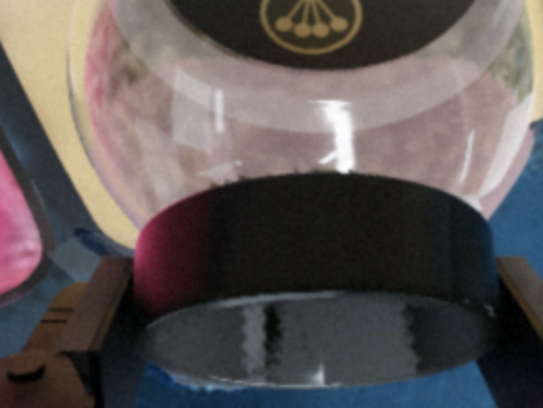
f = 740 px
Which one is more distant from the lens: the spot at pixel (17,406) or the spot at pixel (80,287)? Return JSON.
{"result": "spot at pixel (80,287)"}
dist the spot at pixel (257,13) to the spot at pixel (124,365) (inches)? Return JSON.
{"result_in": 2.4}
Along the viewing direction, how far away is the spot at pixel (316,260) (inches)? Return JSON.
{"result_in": 4.1}
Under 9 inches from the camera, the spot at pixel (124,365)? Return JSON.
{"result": true}
